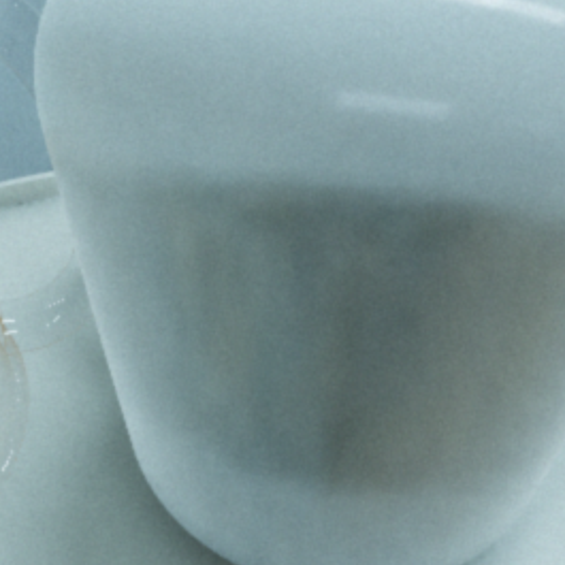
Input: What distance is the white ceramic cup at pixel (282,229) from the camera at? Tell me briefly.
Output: Close to 38 mm.
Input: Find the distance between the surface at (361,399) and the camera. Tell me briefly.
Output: Roughly 47 mm.
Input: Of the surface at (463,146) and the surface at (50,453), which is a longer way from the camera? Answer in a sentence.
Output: My answer is the surface at (50,453).
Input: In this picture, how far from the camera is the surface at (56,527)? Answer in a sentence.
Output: It's about 86 mm away.
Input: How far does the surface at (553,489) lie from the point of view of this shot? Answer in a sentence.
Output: The surface at (553,489) sits about 91 mm away.
